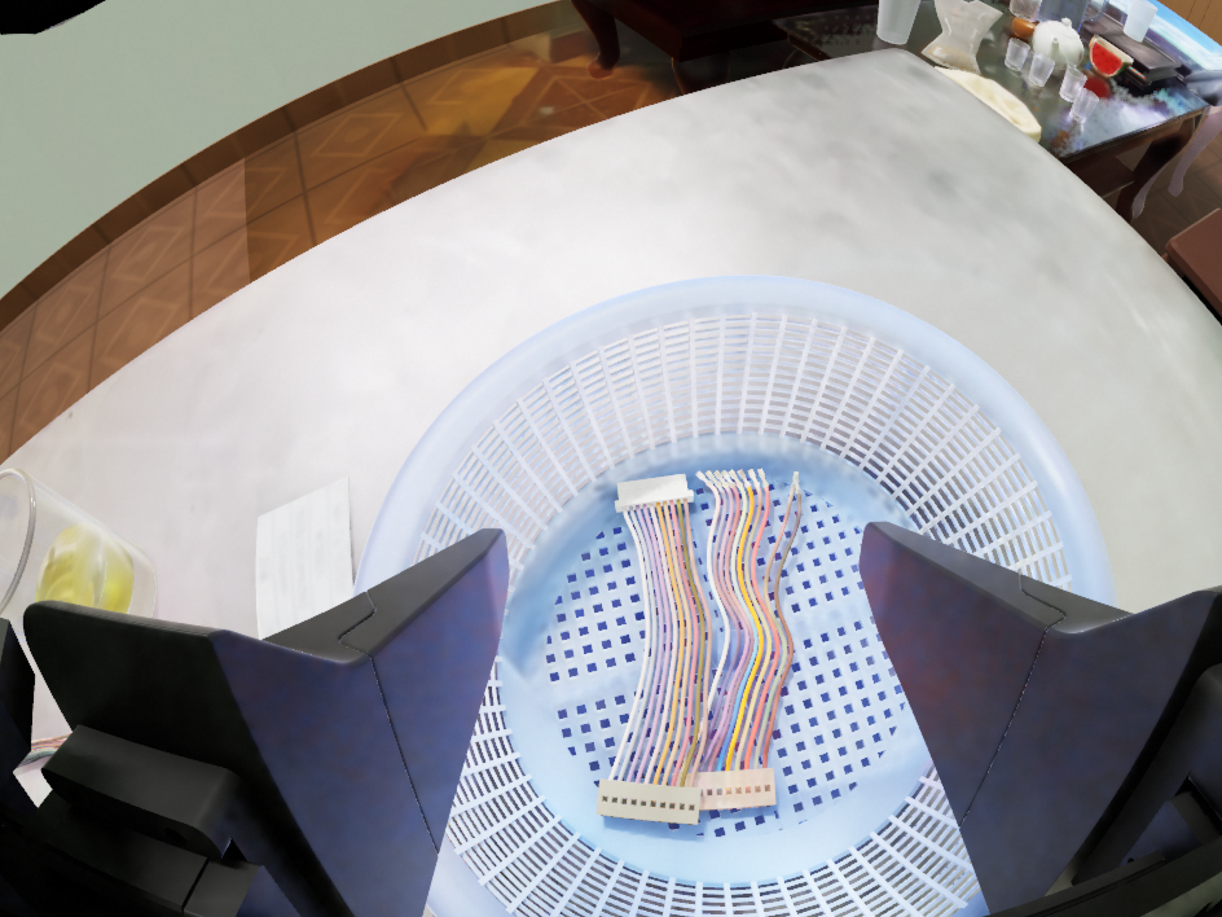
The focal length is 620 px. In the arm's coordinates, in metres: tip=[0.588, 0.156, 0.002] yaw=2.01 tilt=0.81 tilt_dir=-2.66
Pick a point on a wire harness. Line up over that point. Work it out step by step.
Wire harness: pixel (620, 792)
Spot straight below the gripper: (682, 618)
Offset right in the picture: about -0.017 m
Offset up in the picture: about -0.046 m
Picture right, in the arm's axes = (cos(yaw), sin(yaw)) = (cos(2.01), sin(2.01)) = (-0.425, 0.905)
Picture up, in the arm's axes = (-sin(yaw), cos(yaw)) = (-0.905, -0.425)
Move = offset right * picture right + offset up * picture up = -0.017 * (-0.425, 0.905) + (-0.046) * (-0.905, -0.425) = (0.049, 0.004) m
Target = tip + move = (0.588, 0.156) + (0.049, 0.004) = (0.637, 0.160) m
Length of the move = sqrt(0.049^2 + 0.004^2) = 0.049 m
Lined up before moving (within 0.02 m)? 0.049 >= 0.02, so no
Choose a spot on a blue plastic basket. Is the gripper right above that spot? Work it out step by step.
Blue plastic basket: pixel (939, 354)
Spot straight below the gripper: (682, 618)
Offset right in the picture: about 0.073 m
Offset up in the picture: about 0.059 m
Picture right, in the arm's axes = (cos(yaw), sin(yaw)) = (cos(2.01), sin(2.01)) = (-0.425, 0.905)
Picture up, in the arm's axes = (-sin(yaw), cos(yaw)) = (-0.905, -0.425)
Move = offset right * picture right + offset up * picture up = 0.073 * (-0.425, 0.905) + 0.059 * (-0.905, -0.425) = (-0.084, 0.041) m
Target = tip + move = (0.588, 0.156) + (-0.084, 0.041) = (0.504, 0.197) m
Length of the move = sqrt((-0.084)^2 + 0.041^2) = 0.093 m
Lined up (within 0.02 m)? 0.093 >= 0.02, so no
